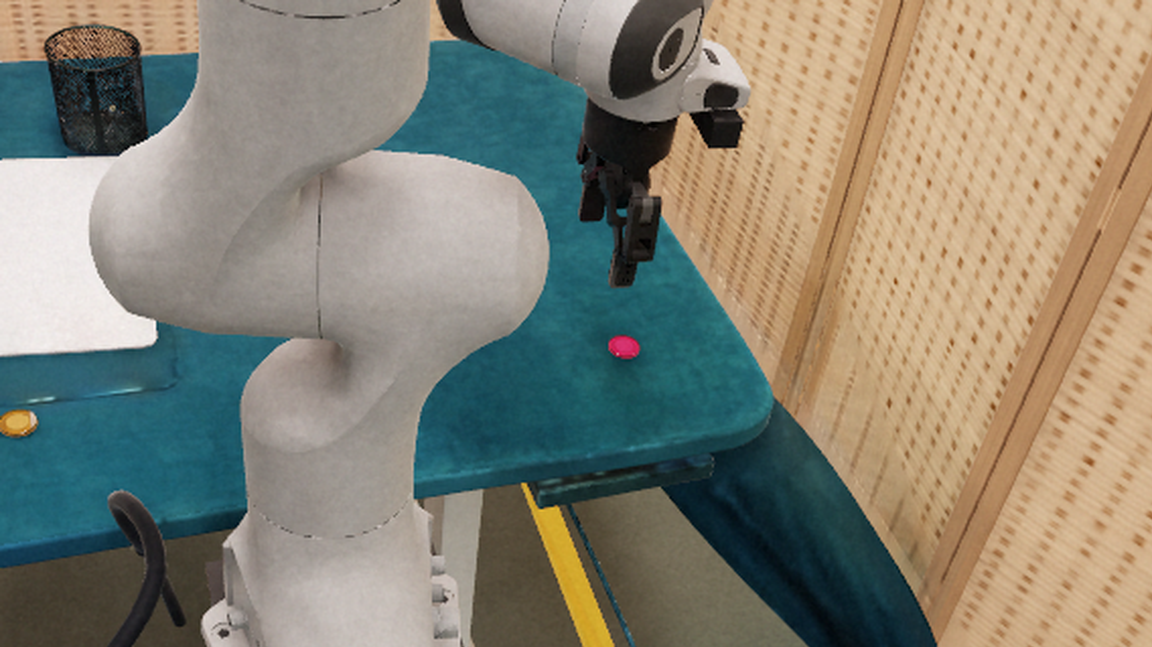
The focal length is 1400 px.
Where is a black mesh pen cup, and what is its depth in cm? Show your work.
Location: (110, 140)
Edges: (52, 94), (143, 86)
Span in pixels = √((143 - 52)² + (94 - 86)²) = 91 px
Actual span ≈ 8.6 cm
Depth = focal length · actual span / span in pixels = 1400 · 8.6 / 91 = 132.3 cm
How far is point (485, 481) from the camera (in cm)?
120.0
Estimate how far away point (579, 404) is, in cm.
126.2
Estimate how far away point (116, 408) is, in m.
1.17
